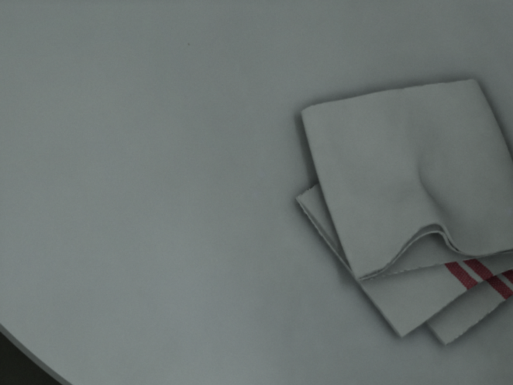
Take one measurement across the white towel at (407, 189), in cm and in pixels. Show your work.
Real size ≈ 20.1 cm
Endpoints: (369, 93), (464, 332)
Size in the image = √((464 - 369)² + (332 - 93)²) = 257 px
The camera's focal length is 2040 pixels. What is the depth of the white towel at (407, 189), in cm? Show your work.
Distance from the camera = focal length × real size / size in the image = 2040 × 20.1 / 257 = 159.5 cm
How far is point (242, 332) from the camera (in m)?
1.57
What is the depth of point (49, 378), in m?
2.28
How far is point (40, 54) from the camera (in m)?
1.59
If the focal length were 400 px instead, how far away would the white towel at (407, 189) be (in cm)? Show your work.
Distance from the camera = focal length × real size / size in the image = 400 × 20.1 / 257 = 31.3 cm
